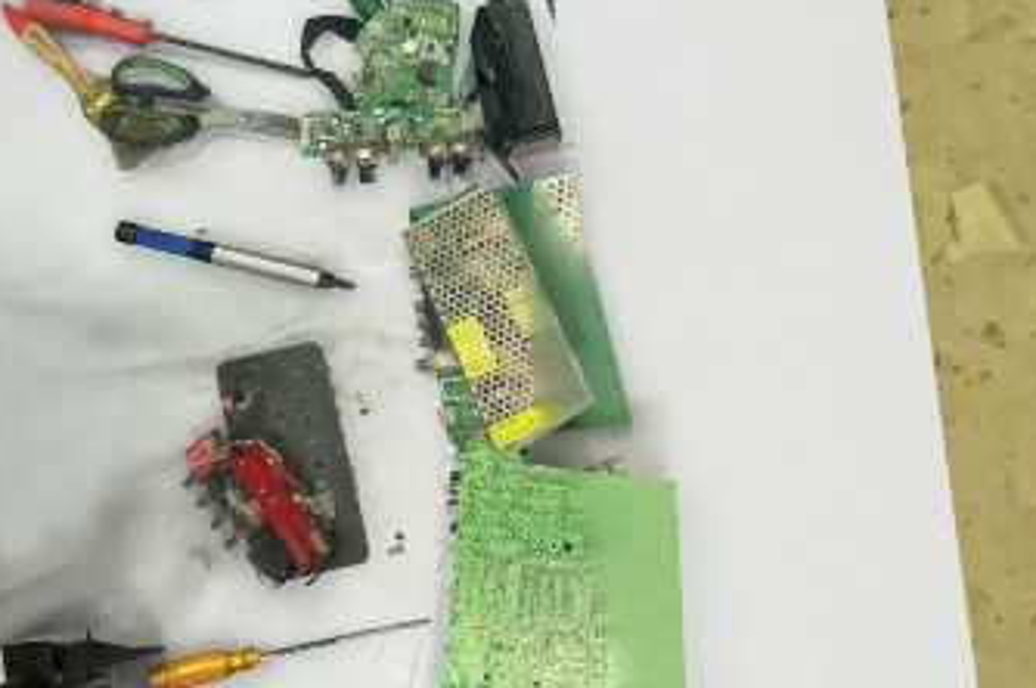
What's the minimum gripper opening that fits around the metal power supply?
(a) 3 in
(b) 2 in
a
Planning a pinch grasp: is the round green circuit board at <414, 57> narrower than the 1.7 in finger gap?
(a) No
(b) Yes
a
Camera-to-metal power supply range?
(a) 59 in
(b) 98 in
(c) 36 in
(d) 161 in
c
